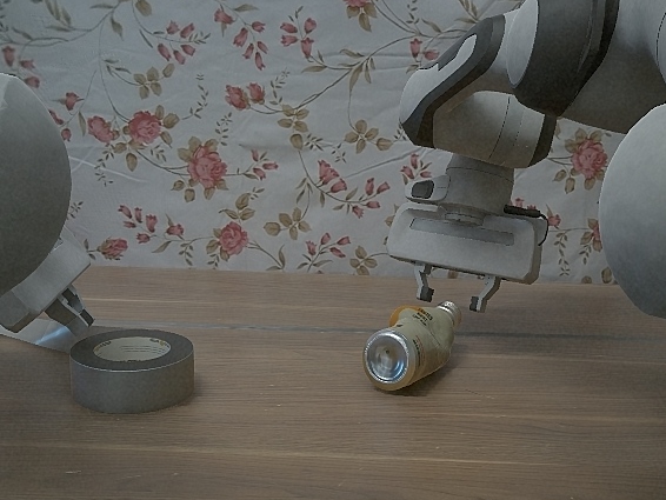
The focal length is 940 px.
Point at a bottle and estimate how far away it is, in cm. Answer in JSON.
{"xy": [408, 350], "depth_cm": 102.8}
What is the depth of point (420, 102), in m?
1.044
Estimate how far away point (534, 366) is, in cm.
114.9
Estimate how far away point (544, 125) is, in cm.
106.7
